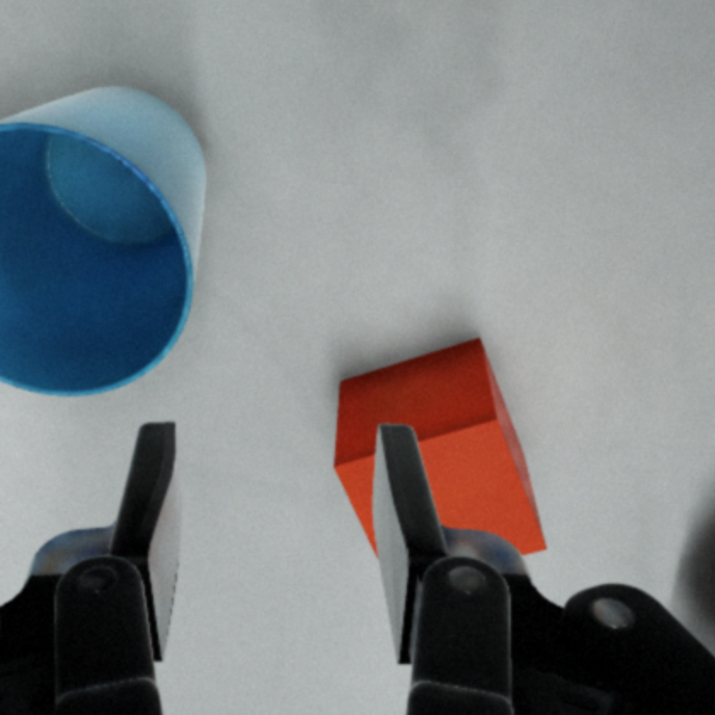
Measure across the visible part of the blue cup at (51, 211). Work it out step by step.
Actual size ≈ 7.8 cm
Endpoints: (19, 112), (111, 389)
Size in pixels = sqrt((111 - 19)^2 + (389 - 112)^2) = 292 px
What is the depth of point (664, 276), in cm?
31.3
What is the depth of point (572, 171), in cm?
30.0
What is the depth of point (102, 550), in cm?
13.8
